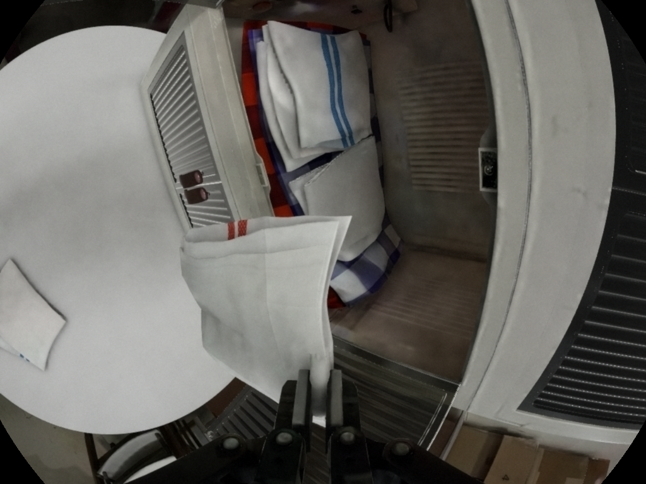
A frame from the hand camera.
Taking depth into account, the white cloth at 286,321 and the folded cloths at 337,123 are 8.7 inches apart.
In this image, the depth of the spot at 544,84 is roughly 2.4 inches.
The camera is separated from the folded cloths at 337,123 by 10.1 inches.
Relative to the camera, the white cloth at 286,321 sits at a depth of 4.6 inches.
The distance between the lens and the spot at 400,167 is 16.8 inches.
